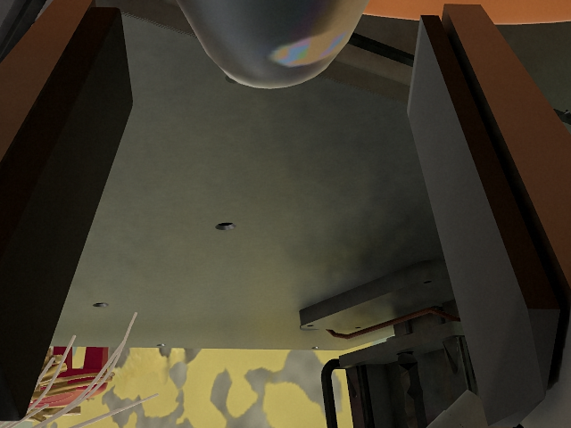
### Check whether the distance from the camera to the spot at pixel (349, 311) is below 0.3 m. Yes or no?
No.

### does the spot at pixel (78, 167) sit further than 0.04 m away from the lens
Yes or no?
Yes.

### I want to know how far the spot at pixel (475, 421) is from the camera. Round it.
0.19 m.

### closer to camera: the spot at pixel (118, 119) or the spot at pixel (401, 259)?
The spot at pixel (118, 119).

